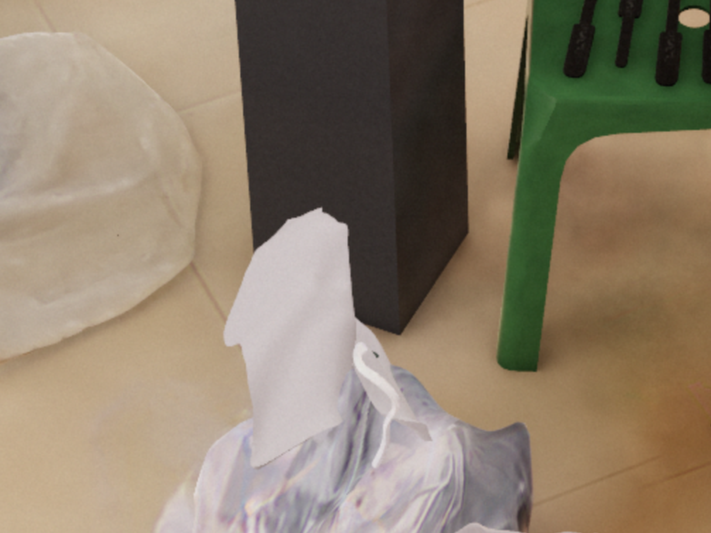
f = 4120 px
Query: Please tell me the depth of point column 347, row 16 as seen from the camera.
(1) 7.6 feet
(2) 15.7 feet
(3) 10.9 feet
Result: (3)
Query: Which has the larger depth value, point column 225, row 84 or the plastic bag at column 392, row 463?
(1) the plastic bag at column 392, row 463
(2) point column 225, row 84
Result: (2)
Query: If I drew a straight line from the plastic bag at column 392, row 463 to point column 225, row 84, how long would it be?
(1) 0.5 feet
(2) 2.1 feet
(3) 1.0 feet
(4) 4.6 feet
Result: (2)
